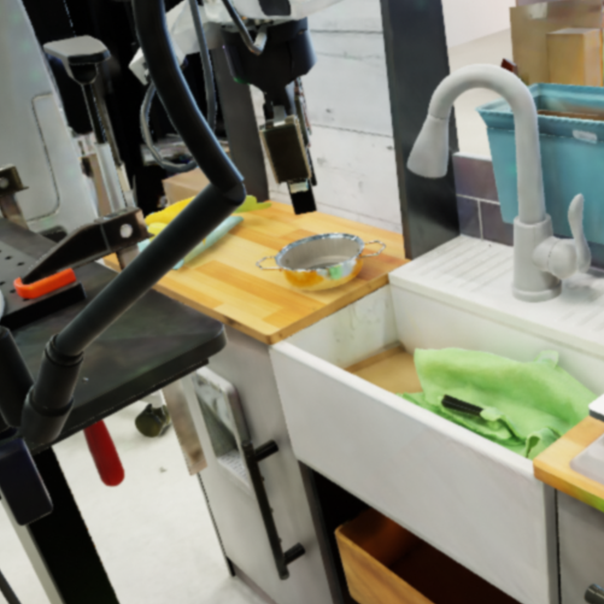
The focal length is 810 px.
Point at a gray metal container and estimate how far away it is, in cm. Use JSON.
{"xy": [338, 258], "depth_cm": 92.6}
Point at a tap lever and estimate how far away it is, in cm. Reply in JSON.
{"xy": [573, 257], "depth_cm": 72.4}
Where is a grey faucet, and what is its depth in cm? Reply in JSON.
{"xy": [493, 77], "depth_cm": 68.6}
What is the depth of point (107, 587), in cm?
81.3
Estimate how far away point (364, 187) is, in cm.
98.5
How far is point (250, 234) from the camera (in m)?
1.04
